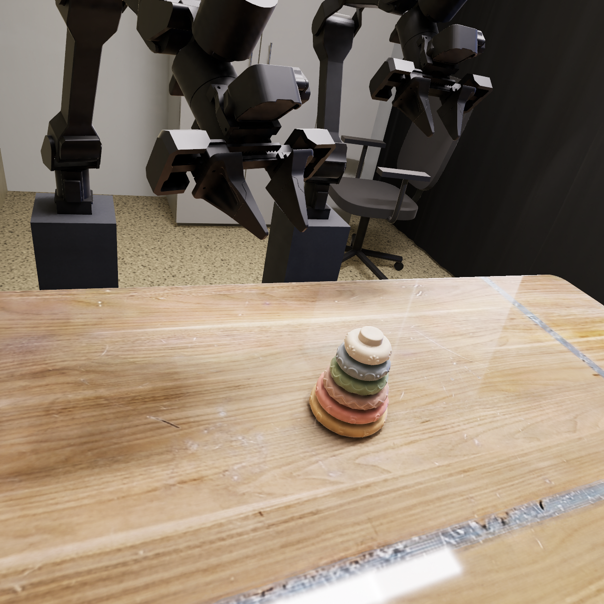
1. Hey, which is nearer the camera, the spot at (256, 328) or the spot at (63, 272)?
The spot at (256, 328).
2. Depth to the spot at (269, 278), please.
118 cm.
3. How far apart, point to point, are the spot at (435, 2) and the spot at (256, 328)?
52 cm.
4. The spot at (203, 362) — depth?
59 cm.
